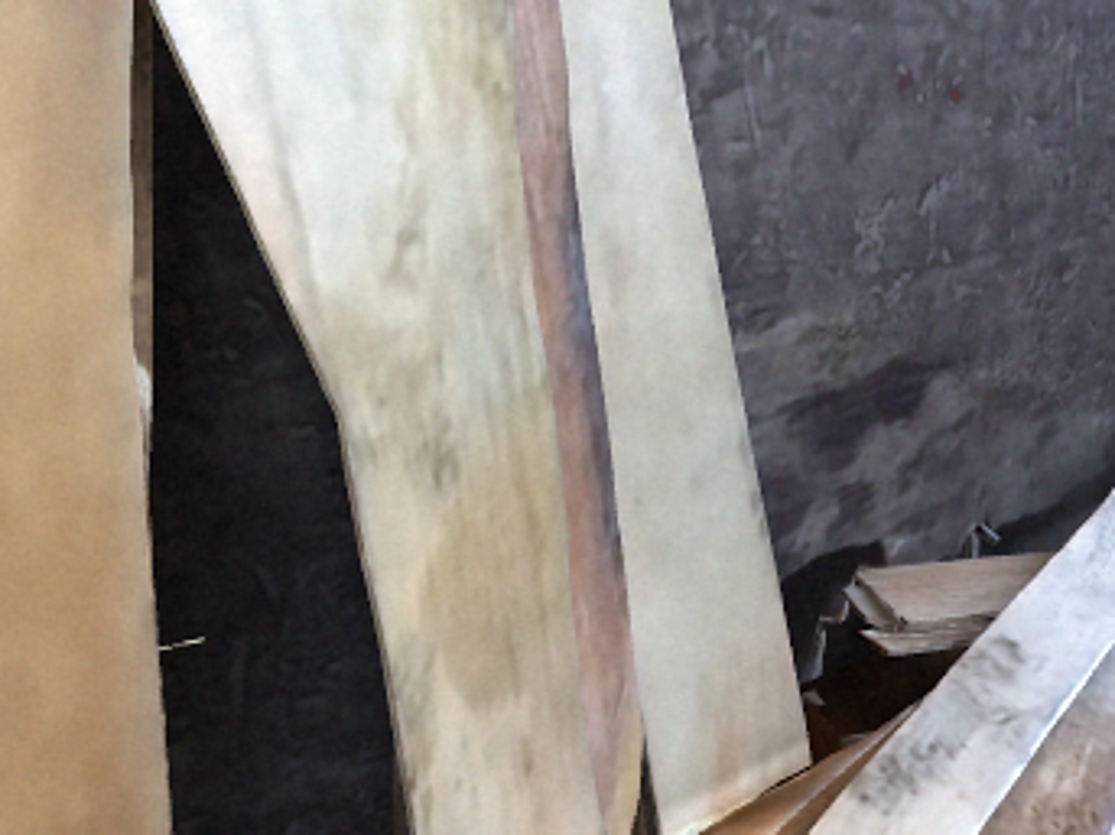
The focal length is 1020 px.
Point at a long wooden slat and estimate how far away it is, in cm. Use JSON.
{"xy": [1071, 631], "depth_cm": 34.2}
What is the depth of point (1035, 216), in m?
0.40
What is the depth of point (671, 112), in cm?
25.8
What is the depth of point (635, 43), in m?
0.25
